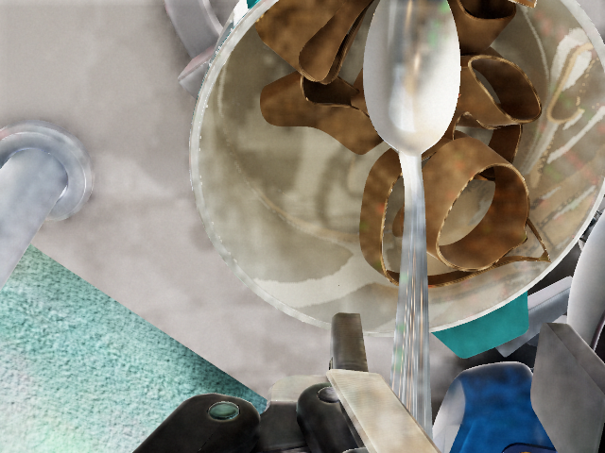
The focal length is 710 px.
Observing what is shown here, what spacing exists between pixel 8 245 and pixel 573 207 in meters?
0.18

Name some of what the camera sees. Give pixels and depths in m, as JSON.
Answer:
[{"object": "brown curled strip", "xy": [471, 252], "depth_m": 0.242}, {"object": "spoon", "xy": [393, 55], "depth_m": 0.218}]

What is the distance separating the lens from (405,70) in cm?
22.0

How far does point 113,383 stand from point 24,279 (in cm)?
11.8

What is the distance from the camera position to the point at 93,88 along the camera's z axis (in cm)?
27.8

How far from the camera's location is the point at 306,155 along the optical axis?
26.5 cm

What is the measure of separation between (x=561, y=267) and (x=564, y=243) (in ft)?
0.39

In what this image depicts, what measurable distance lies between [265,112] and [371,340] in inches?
5.78

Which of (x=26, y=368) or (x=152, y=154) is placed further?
(x=26, y=368)

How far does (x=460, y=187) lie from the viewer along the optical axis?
227mm

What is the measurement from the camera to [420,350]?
201 millimetres

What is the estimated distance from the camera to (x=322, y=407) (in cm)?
11.8

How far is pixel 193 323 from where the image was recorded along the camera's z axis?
335 millimetres

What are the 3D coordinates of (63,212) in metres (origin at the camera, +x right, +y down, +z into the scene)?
(-0.099, -0.006, 0.295)

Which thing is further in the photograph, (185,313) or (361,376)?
(185,313)

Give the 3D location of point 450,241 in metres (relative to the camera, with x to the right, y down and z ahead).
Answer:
(0.056, 0.006, 0.267)

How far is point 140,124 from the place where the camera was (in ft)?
0.94
